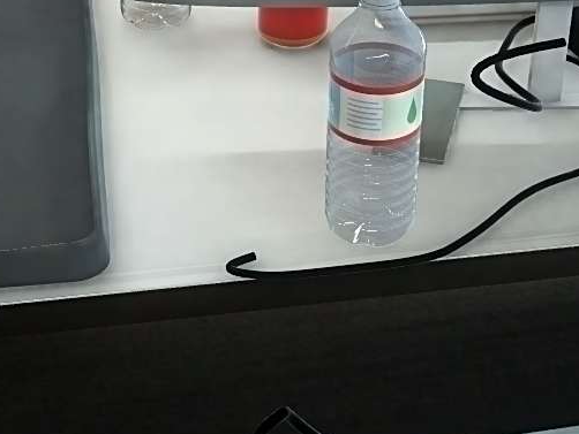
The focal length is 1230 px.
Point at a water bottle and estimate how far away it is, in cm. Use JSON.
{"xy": [392, 61], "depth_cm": 79.6}
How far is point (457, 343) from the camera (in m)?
1.88
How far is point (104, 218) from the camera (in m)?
0.87
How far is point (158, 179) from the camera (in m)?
0.94
